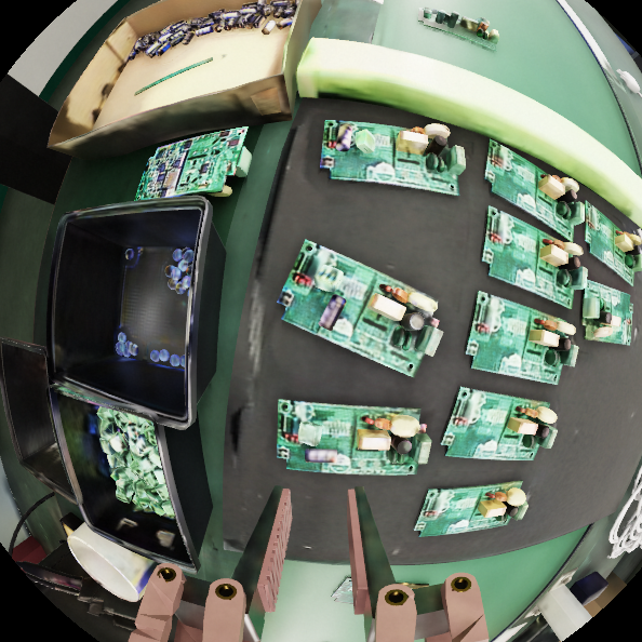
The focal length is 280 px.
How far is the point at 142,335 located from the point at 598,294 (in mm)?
339

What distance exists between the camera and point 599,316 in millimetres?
132

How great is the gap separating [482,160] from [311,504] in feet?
0.850

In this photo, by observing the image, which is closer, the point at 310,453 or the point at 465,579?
the point at 465,579

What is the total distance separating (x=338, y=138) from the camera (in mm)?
139

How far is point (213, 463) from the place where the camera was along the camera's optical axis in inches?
6.37

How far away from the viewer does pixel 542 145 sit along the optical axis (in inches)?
4.95

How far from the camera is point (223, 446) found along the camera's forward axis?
0.529 ft

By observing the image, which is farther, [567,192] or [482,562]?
[482,562]

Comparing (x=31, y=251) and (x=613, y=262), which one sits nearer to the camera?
(x=613, y=262)

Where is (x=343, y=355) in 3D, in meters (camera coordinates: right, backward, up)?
(0.012, -0.153, -0.019)

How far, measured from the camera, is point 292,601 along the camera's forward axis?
16.9 cm

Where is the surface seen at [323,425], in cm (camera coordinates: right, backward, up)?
(0.1, -15.1, -6.0)

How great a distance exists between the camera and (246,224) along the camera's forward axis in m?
0.157

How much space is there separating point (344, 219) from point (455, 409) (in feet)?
0.425

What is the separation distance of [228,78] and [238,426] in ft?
0.846

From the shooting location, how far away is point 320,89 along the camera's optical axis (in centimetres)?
13.9
